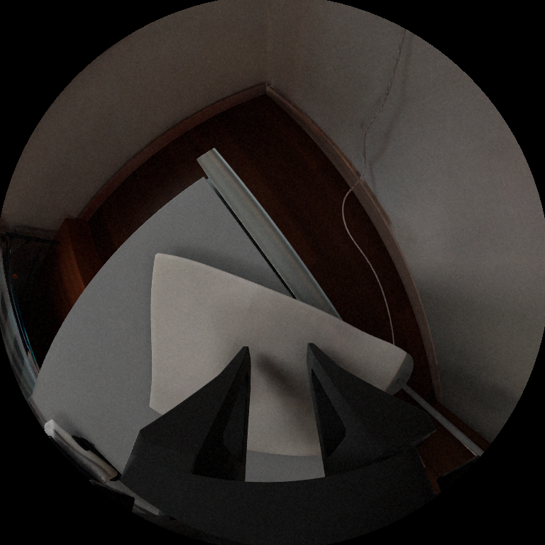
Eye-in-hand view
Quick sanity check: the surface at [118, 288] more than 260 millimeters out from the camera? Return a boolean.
false

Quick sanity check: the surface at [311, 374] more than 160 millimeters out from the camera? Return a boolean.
false

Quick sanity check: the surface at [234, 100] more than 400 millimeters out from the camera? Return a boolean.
true

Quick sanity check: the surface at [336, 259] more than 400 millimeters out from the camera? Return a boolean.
true

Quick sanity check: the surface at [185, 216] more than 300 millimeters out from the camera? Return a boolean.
false

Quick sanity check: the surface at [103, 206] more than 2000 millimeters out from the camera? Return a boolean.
false

